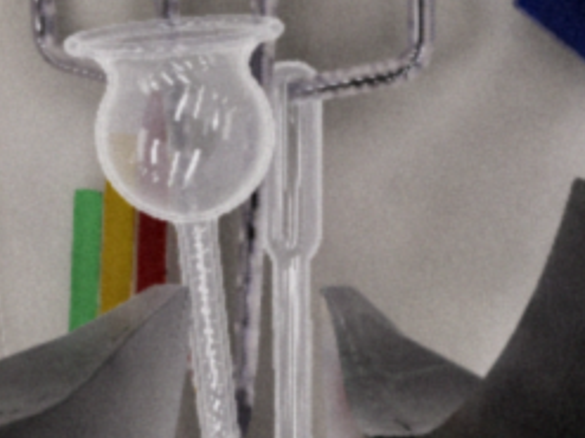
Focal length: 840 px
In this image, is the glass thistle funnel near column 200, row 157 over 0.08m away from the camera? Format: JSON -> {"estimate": true}
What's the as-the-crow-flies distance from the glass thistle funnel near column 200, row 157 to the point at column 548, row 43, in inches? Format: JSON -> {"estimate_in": 2.9}
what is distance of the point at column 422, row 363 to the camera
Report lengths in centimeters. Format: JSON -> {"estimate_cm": 8.2}
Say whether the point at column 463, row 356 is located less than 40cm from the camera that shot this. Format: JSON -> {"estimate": true}
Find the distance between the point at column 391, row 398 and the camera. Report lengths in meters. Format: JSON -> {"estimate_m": 0.068}
